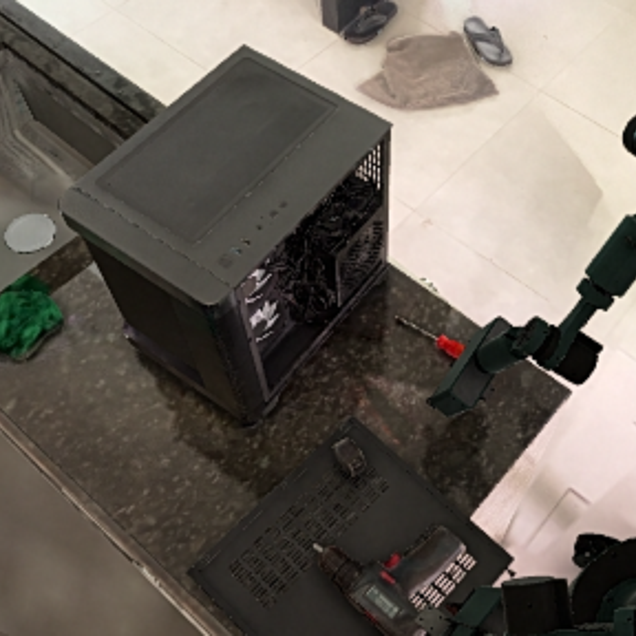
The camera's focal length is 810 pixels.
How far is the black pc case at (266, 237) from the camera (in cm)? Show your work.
Actual size: about 45.1 cm
Edge pixels: (140, 130), (351, 310)
Apparent size = sqrt((351 - 140)^2 + (310 - 130)^2) = 277 px
Distance = focal length * actual size / apparent size = 810 * 45.1 / 277 = 131.9 cm
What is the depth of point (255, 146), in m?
1.118
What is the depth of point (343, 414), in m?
1.332
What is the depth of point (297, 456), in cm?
129.0
